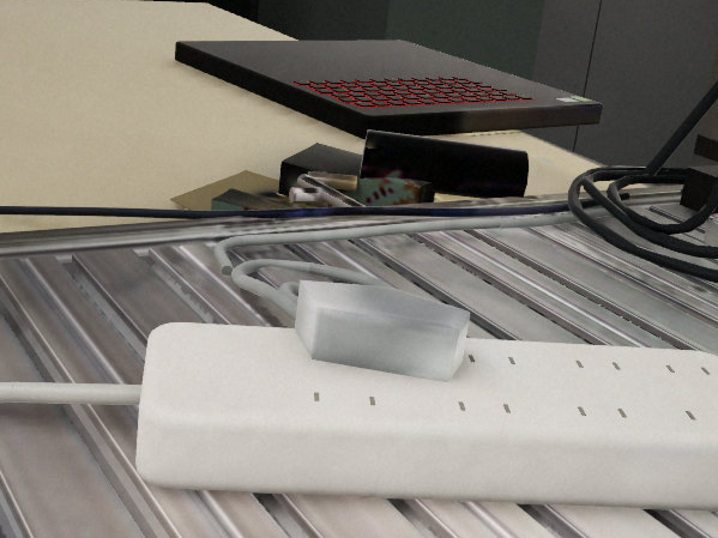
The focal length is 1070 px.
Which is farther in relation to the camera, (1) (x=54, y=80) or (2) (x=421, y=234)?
(1) (x=54, y=80)

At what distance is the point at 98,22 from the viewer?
142.2 cm

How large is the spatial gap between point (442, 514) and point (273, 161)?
539mm

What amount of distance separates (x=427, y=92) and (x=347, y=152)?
1.047ft

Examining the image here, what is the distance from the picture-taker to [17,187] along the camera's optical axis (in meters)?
0.72

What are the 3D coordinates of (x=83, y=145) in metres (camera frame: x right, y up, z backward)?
(-0.216, 0.097, -0.834)

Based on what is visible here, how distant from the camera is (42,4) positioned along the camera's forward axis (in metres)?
1.52

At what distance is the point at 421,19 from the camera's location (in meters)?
2.73

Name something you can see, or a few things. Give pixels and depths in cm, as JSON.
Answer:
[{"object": "black laptop", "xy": [471, 102], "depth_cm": 105.2}, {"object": "white power strip", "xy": [453, 417], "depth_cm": 35.4}]

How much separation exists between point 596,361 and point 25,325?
0.807ft

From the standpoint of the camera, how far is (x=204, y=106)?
101.3 cm

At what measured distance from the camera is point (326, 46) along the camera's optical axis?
4.241 ft

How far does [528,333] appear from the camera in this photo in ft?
1.64

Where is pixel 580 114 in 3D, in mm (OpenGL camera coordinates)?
(230, 160, -1110)

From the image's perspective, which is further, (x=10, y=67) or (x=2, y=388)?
(x=10, y=67)

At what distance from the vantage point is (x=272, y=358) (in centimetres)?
38.0

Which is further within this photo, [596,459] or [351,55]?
[351,55]

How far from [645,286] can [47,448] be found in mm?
348
